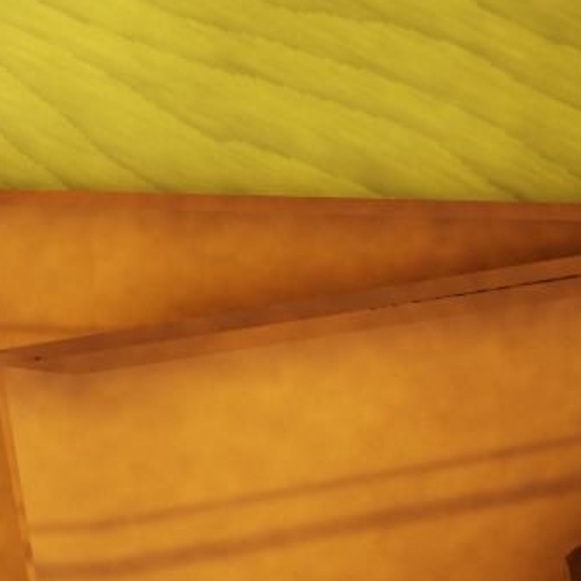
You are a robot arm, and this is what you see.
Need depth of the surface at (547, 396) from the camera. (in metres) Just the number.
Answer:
0.122
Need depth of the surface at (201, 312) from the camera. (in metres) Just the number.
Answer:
0.142
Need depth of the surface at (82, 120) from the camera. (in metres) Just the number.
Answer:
0.141
